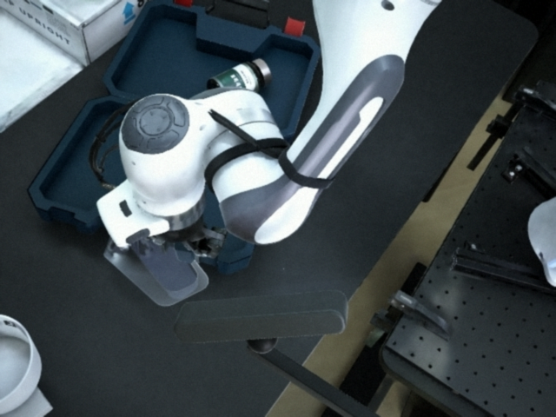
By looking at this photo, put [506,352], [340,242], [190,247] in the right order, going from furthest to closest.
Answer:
[340,242]
[506,352]
[190,247]

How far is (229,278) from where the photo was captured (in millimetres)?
996

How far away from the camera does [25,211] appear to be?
1.023 m

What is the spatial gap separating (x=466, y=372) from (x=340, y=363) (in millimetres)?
852

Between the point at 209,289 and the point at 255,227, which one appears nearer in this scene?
the point at 255,227

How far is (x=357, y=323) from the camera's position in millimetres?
1751

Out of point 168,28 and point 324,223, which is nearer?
point 324,223

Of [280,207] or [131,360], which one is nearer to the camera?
[280,207]

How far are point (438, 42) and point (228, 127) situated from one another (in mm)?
860

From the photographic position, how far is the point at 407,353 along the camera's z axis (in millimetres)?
872

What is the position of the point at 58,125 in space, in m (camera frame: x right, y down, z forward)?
(-0.412, -0.156, 1.116)

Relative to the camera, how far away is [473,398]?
84.8 centimetres

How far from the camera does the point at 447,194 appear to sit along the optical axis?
2.006 metres

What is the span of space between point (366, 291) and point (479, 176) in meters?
0.613

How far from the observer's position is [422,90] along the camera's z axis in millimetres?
1242

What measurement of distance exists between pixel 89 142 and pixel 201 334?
59.4 cm

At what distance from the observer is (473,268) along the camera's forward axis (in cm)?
91.7

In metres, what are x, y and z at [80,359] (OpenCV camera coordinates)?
(-0.302, 0.231, 0.909)

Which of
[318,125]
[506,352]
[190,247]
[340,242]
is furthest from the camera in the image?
[340,242]

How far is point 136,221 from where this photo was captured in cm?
70.2

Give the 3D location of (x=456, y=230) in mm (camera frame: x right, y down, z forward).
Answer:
(295, 37, 981)

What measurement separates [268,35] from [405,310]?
637 mm

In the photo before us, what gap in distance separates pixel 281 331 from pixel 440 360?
1.290 ft
